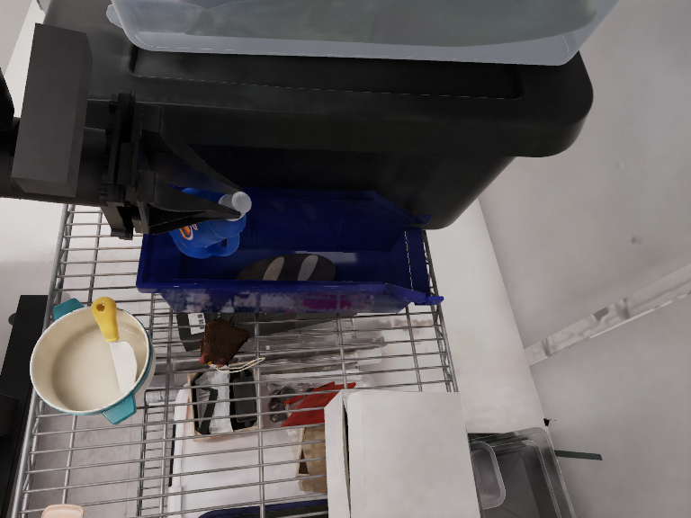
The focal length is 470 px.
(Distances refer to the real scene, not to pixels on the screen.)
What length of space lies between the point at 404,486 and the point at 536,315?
1112 mm

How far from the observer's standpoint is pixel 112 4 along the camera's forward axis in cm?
40.4

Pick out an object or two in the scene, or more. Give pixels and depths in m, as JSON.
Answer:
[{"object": "brown shaggy toy", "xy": [216, 335], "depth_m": 0.590}, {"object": "toy knife", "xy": [120, 355], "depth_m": 0.564}]

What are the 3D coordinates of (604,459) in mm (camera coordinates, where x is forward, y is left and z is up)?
(1182, -651, -506)

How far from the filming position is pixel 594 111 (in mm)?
1142

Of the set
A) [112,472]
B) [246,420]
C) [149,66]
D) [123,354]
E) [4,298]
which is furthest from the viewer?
[4,298]

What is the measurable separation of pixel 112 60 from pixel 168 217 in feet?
0.547

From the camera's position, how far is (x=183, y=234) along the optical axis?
0.472m

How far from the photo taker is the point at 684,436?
37.63 inches

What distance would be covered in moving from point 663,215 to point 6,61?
2061mm

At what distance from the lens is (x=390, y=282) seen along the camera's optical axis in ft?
2.274

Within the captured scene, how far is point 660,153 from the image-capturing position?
3.177ft

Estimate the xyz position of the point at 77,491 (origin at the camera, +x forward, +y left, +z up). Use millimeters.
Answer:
(1142, 651, -565)

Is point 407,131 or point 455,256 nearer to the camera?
point 407,131

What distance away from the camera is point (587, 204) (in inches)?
46.65

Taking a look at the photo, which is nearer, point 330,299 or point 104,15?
point 104,15

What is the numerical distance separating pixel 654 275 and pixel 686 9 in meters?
0.523

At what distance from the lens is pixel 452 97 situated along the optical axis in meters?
0.465
